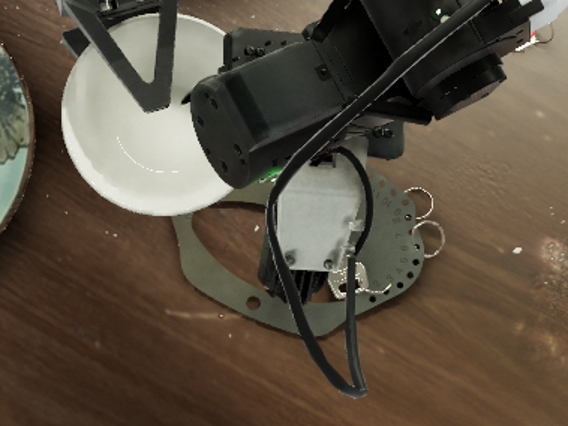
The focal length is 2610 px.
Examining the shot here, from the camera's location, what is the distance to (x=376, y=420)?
5.319ft

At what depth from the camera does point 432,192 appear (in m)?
1.652

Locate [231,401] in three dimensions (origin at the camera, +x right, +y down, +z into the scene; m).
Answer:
(-0.033, 0.117, 1.618)

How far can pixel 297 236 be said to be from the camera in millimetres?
1393

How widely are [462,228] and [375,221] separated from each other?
57mm

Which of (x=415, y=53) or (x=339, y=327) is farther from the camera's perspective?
(x=339, y=327)

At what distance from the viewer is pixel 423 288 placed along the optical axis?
1639 millimetres

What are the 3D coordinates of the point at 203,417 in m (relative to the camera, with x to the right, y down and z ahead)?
(-0.050, 0.127, 1.615)

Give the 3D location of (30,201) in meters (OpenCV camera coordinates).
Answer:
(-0.159, -0.007, 1.635)

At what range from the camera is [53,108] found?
1.648m

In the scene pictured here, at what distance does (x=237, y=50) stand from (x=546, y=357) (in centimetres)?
35.8

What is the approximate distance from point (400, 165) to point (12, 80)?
9.87 inches

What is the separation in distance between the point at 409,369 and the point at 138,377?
6.66 inches

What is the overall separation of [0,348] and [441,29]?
0.501 m

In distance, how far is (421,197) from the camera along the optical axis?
1.651 meters

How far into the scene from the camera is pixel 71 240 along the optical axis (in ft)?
5.353

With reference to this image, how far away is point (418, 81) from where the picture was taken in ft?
4.080

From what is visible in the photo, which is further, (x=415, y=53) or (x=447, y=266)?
(x=447, y=266)

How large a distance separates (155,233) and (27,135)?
0.100 m

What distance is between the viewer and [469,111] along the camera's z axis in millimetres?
1664
